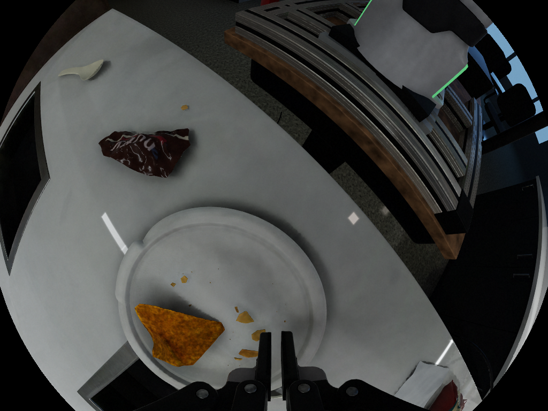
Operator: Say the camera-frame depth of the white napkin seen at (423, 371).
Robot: 5.0 in
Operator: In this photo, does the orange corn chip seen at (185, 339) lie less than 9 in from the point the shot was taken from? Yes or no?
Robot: Yes
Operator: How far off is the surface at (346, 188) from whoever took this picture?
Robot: 43.4 in
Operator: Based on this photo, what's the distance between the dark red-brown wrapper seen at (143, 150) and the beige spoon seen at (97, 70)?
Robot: 6.8 in
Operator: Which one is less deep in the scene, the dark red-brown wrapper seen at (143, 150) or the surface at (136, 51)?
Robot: The dark red-brown wrapper seen at (143, 150)
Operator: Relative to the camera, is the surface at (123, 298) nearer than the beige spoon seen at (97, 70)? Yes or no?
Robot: Yes
